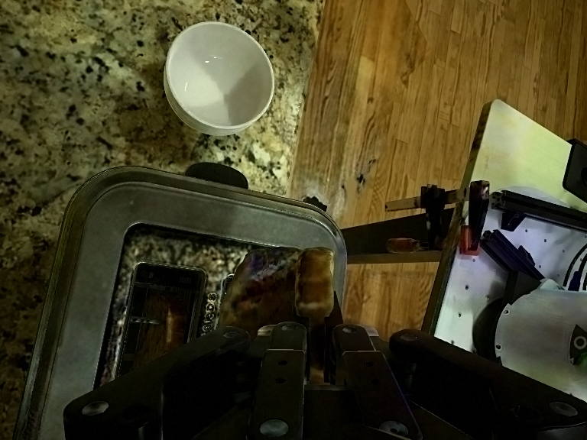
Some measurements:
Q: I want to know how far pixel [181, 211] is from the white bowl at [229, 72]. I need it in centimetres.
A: Approximately 26.8 cm.
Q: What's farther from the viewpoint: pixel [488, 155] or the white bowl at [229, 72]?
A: Pixel [488, 155], it's more distant.
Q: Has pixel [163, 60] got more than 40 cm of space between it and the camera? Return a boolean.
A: true
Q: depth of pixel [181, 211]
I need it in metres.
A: It's about 0.273 m away.
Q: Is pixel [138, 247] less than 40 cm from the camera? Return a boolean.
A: true
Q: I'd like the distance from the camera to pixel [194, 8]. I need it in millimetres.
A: It's 494 mm away.
